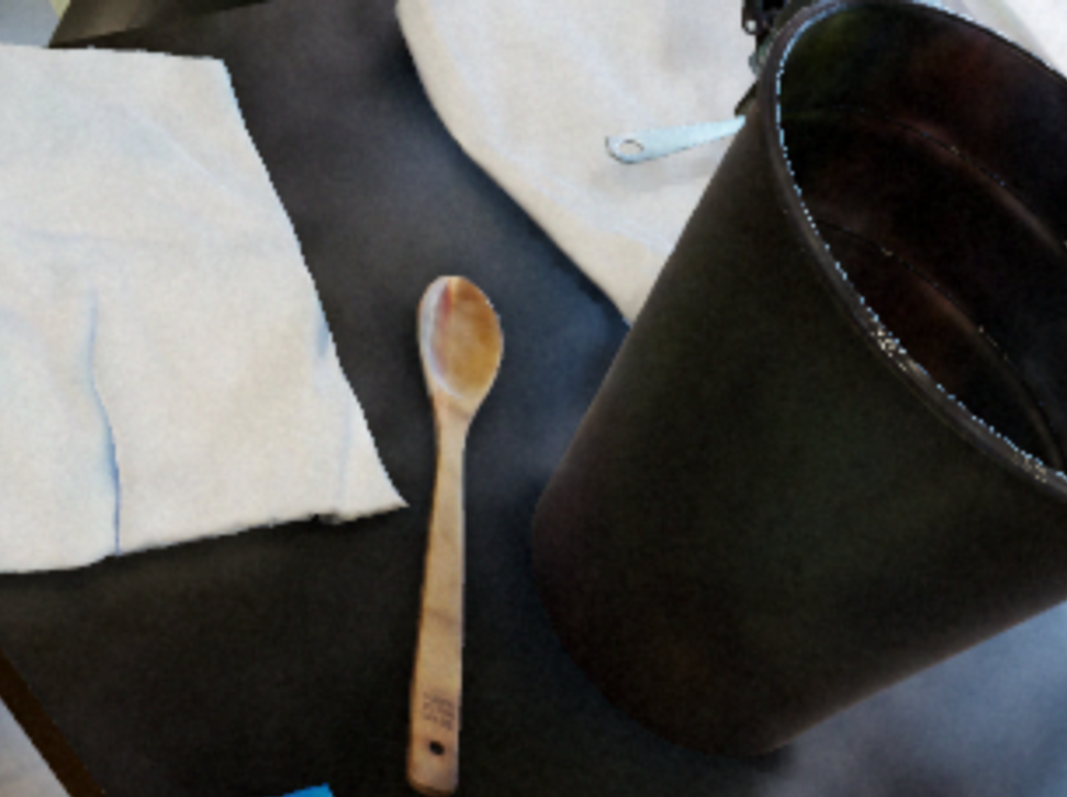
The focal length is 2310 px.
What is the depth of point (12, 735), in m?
1.78
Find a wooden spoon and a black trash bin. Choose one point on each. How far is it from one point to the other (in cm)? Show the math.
Wooden spoon: pixel (467, 326), depth ≈ 114.2 cm
Black trash bin: pixel (960, 326), depth ≈ 109.9 cm
Offset across the image ≈ 23.6 cm
Depth offset = 114.2 - 109.9 = 4.3 cm
Distance = sqrt(offset across the image^2 + depth offset^2) = sqrt(23.6^2 + 4.3^2) = 24.0 cm
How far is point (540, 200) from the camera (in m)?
1.21
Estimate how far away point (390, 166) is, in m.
1.19
